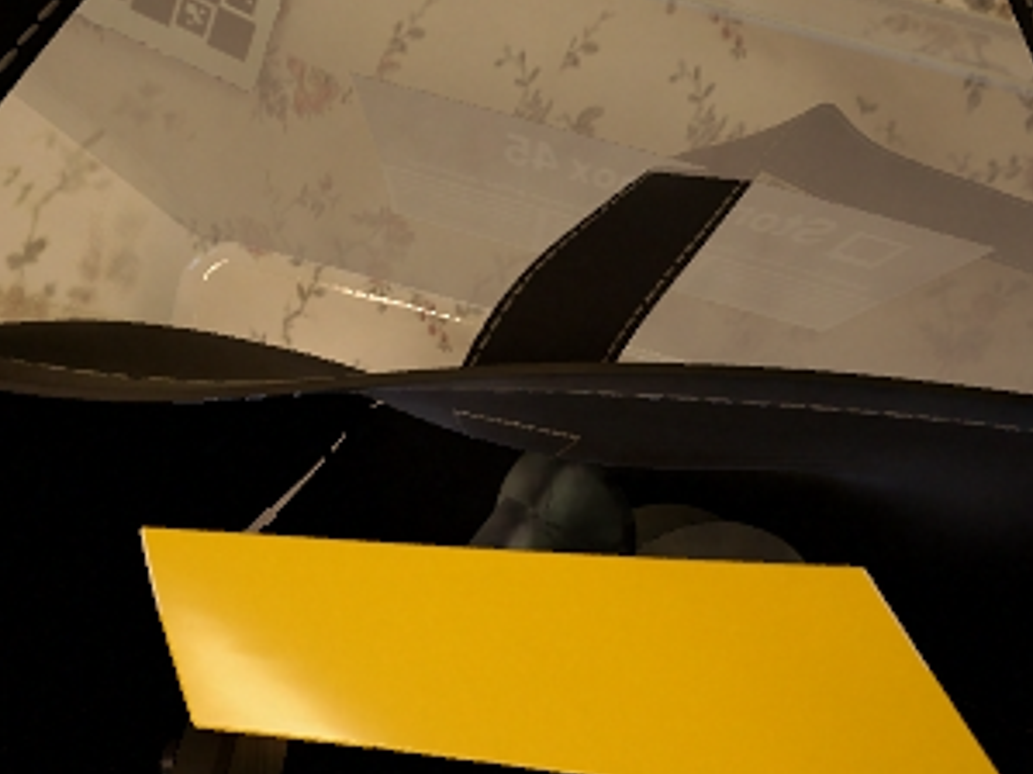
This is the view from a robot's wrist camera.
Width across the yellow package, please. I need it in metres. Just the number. 0.02
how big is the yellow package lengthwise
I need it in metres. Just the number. 0.08
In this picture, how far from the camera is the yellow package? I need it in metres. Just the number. 0.07
